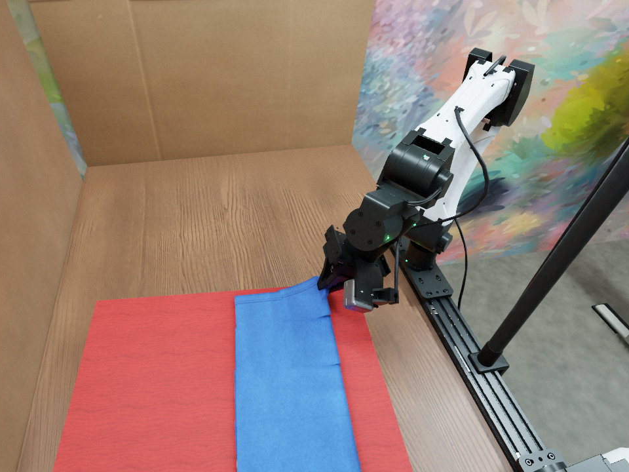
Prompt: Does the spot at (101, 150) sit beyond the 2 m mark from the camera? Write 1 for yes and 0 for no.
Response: 0

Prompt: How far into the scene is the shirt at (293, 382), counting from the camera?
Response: 0.600 m

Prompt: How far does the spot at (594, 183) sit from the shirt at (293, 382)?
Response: 1.804 m

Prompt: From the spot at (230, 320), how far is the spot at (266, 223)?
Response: 0.380 m

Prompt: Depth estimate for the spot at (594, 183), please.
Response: 1.843 m

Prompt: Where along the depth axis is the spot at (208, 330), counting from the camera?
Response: 0.658 m

